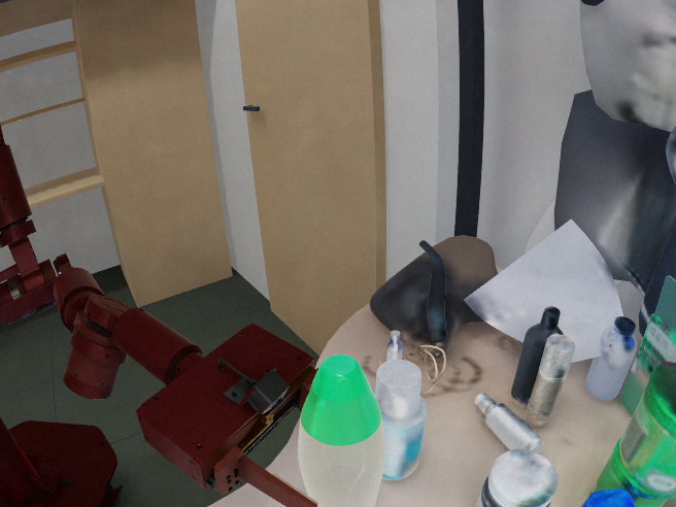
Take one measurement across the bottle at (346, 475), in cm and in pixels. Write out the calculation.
Physical size ≈ 5.7 cm
Opposite edges: (301, 475), (382, 475)
Size in pixels = 382 − 301 = 81 px
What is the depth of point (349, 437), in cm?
25.9
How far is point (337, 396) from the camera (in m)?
0.252
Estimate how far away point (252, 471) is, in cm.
30.0
